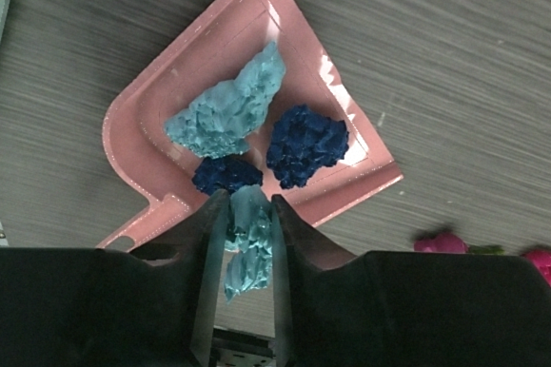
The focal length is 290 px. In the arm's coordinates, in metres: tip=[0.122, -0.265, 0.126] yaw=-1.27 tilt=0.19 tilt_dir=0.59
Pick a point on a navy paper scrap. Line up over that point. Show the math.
Navy paper scrap: pixel (303, 134)
Going straight down, the gripper lands at: (256, 135)
Offset right in the picture ~ 0.024 m
Offset up in the picture ~ 0.014 m
Picture right, in the arm's axes = (cos(yaw), sin(yaw)) = (cos(-1.27), sin(-1.27)) = (0.296, -0.955)
Picture up, in the arm's axes = (-sin(yaw), cos(yaw)) = (0.955, 0.296)
Move = offset right * picture right + offset up * picture up = 0.024 * (0.296, -0.955) + 0.014 * (0.955, 0.296) = (0.020, -0.019) m
New position = tip + move = (0.122, -0.265) + (0.020, -0.019) = (0.142, -0.284) m
Length of the move = sqrt(0.020**2 + (-0.019)**2) = 0.028 m
Lined up to begin with (within 0.02 m)? 0.028 >= 0.02, so no
